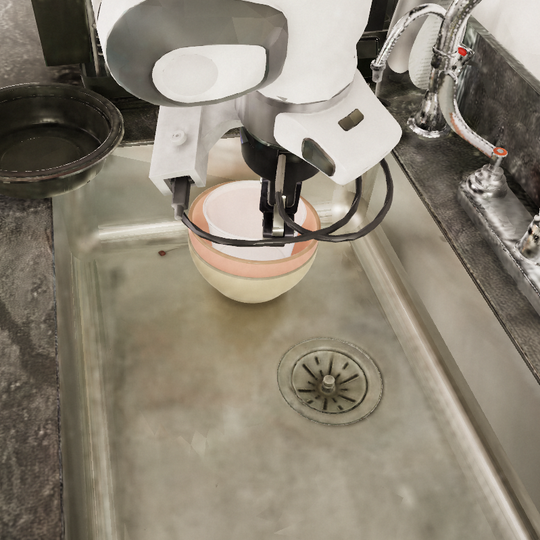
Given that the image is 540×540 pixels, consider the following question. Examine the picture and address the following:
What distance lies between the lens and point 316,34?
16.25 inches

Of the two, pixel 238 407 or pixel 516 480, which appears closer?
pixel 516 480

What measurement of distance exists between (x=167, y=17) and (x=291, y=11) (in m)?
0.076

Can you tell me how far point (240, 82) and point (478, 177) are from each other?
38.3 centimetres

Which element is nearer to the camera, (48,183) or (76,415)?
(76,415)

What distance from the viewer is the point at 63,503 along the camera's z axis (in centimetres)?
46.6

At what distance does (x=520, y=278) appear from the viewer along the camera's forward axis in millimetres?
643

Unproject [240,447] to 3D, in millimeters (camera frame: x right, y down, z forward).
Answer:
(-30, 176, 670)

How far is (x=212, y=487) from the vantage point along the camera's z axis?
638 millimetres

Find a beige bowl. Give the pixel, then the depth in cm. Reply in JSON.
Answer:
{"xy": [253, 290], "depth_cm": 74.2}

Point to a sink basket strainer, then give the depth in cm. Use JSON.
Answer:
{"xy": [319, 374], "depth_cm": 76.3}

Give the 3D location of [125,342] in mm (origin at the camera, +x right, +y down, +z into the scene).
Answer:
(-161, 80, 747)

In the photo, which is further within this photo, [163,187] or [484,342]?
[484,342]

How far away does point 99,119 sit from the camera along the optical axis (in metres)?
0.750

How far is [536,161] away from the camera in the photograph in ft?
2.395

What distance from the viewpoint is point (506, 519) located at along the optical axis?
24.72 inches

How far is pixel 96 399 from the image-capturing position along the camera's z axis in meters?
0.689

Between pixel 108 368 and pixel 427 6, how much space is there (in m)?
0.510

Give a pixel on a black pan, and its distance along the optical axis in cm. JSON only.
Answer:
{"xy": [59, 159], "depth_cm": 73.1}

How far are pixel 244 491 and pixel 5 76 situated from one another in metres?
0.595
